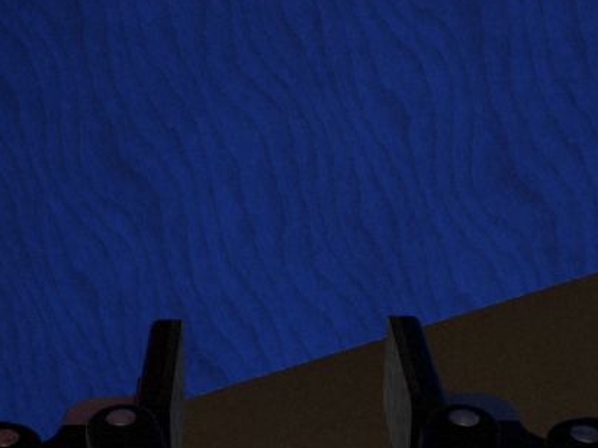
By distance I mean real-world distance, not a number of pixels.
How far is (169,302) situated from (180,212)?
0.028m

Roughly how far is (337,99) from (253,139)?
0.089 feet

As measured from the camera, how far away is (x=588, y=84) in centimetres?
30.6

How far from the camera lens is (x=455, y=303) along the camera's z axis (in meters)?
0.317

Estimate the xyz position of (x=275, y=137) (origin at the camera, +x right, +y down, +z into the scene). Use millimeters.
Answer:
(-7, -25, 315)

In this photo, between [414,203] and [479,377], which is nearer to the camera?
[414,203]

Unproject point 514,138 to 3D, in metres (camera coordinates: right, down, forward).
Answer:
(0.061, -0.024, 0.310)

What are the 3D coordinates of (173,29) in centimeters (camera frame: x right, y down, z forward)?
(-3.7, -5.7, 31.4)

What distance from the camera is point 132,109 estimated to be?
0.318 metres

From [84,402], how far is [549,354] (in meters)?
0.252

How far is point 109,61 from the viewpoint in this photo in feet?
1.039

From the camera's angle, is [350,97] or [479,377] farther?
[479,377]

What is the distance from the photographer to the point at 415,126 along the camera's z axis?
1.022 ft

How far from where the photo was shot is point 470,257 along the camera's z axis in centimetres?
31.5

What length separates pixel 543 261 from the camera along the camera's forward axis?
31.3cm

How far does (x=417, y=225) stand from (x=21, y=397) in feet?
0.442

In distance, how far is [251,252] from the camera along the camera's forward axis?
0.321 metres

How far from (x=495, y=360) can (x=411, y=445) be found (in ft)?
0.743

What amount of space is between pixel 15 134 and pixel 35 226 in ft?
0.094

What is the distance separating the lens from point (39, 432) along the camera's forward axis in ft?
1.096

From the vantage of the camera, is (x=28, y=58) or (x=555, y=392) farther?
(x=555, y=392)
